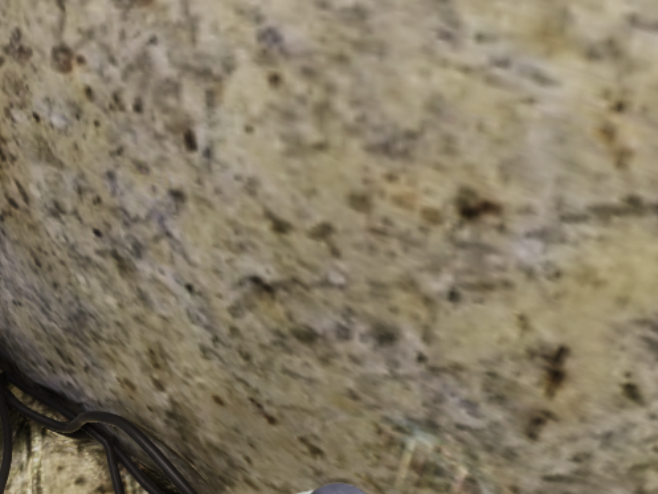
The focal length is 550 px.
[request] Is pixel 114,449 farther from the camera than pixel 134,433, or is it the other way around?
[reply] Pixel 114,449 is deeper.
[request] Could you estimate how far pixel 41,476 is from the camera?
[reply] Its depth is about 32 centimeters.
[request] Depth reading at pixel 138,473?
[reply] It's about 31 centimeters away.
[request] Can you tell me which is farther away, pixel 77,453 or pixel 109,417?
[reply] Pixel 77,453 is more distant.
[request] What's the z-distance of pixel 0,452 from the camera?
[reply] Approximately 33 centimeters.
[request] Length of the straight line joining pixel 41,476 and pixel 109,417?
[reply] Just about 10 centimeters.
